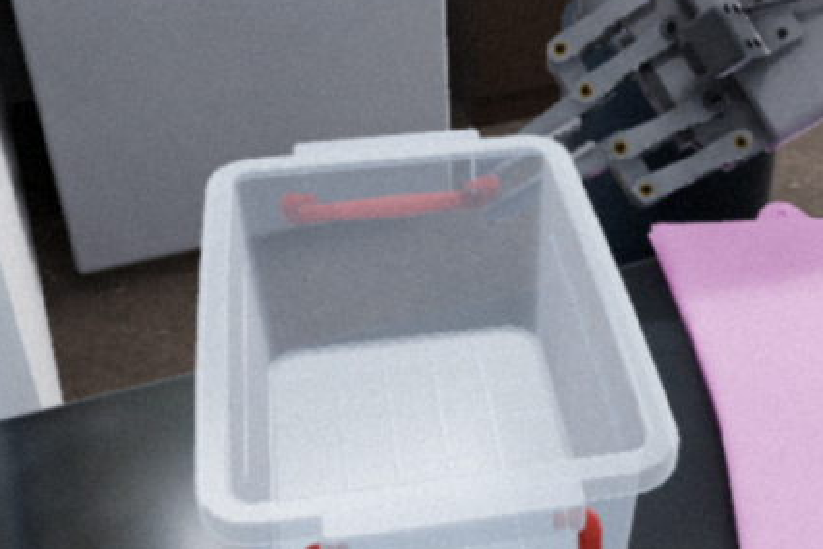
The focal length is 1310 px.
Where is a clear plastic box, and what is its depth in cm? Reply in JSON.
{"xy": [368, 290], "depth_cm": 53.9}
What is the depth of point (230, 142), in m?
1.89
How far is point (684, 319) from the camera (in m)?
0.57
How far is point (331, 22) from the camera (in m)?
1.86
